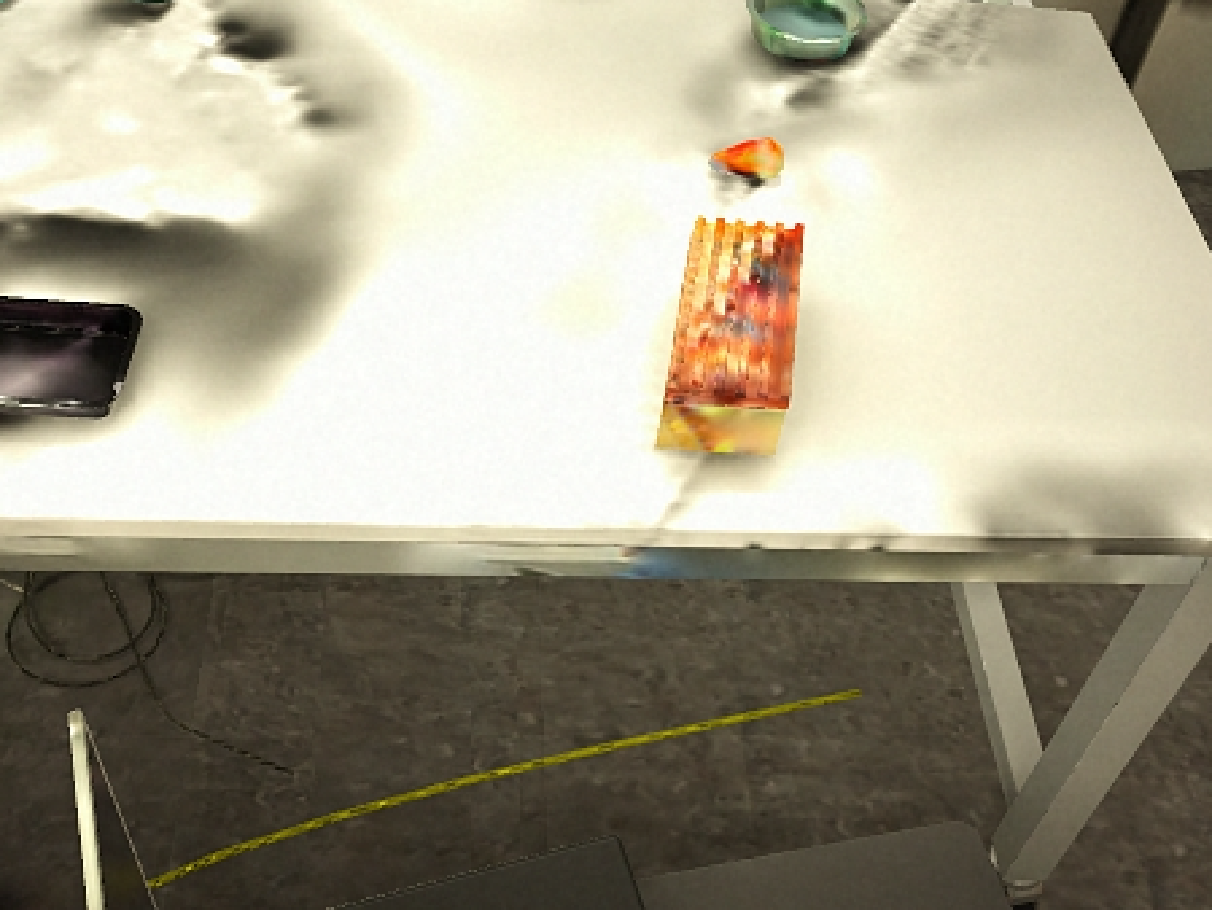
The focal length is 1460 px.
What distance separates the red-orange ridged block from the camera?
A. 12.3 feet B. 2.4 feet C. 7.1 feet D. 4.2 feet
D. 4.2 feet
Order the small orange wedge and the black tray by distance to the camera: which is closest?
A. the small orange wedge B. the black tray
B. the black tray
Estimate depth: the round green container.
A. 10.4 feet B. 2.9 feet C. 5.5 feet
C. 5.5 feet
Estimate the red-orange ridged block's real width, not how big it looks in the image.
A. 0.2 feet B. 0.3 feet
B. 0.3 feet
